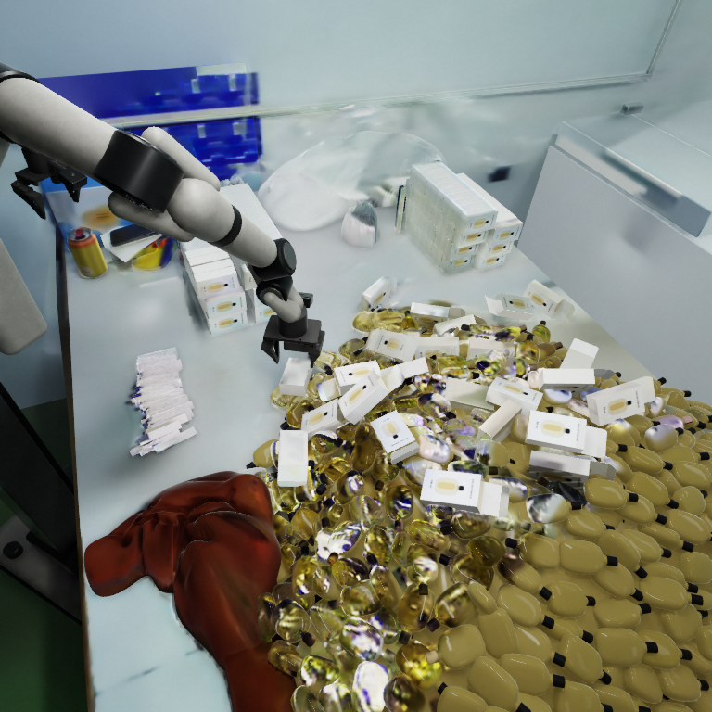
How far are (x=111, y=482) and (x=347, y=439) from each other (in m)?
0.440

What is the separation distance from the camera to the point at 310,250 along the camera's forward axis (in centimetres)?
146.4

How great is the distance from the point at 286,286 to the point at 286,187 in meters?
0.791

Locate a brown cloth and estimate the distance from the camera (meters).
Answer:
[236, 555], 0.751 meters

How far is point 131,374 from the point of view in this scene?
1.113 meters

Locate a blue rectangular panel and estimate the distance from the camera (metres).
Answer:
[199, 98], 1.433 metres

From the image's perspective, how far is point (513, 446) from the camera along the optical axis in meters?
0.882

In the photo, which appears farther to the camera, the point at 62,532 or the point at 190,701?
the point at 62,532

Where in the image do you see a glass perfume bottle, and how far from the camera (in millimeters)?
[282, 501], 876 millimeters

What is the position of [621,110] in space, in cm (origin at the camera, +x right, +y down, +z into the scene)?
(108.5, -100.2, 207.1)

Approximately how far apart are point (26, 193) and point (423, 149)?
45.30 inches

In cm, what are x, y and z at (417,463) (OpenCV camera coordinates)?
(10.2, 17.7, 83.8)

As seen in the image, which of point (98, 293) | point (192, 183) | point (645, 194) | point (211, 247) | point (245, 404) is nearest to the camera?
point (192, 183)

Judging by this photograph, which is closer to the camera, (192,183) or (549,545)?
(192,183)

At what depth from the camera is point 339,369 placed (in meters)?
1.016

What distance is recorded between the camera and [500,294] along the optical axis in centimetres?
125.1

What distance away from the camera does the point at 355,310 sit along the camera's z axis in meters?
1.293

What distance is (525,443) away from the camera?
0.893 m

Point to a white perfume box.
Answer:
(300, 371)

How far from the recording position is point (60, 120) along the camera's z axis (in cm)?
59.2

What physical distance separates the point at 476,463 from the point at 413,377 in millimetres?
209
